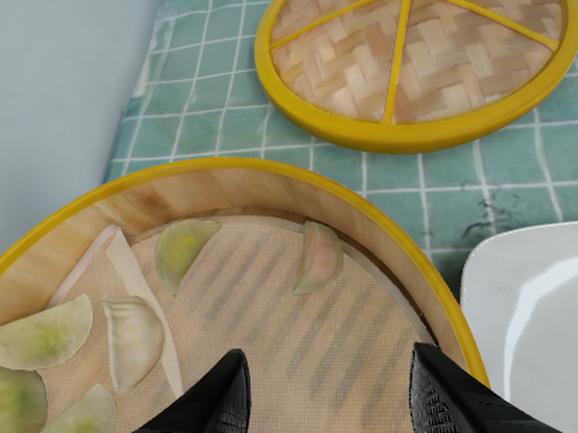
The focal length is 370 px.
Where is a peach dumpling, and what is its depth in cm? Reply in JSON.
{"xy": [317, 263], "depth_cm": 19.6}
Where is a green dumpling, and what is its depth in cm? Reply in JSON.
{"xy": [197, 234], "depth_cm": 22.2}
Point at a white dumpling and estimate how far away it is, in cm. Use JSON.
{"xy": [128, 326], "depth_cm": 18.8}
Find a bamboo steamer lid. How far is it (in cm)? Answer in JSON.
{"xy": [376, 16], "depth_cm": 28.2}
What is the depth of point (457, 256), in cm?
22.5
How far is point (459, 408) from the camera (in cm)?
7.6
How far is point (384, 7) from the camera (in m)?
0.283
